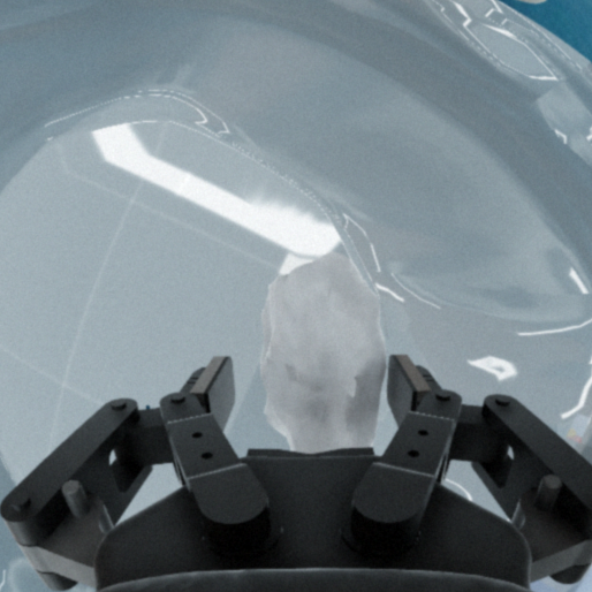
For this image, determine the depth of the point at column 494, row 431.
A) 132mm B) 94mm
B

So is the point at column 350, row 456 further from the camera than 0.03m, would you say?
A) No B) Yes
B

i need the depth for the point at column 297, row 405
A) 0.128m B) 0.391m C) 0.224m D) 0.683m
A

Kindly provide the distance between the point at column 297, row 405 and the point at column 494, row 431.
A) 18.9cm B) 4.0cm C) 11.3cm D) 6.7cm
D

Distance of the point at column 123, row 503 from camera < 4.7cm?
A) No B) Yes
A

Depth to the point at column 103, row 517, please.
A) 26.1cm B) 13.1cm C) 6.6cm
C

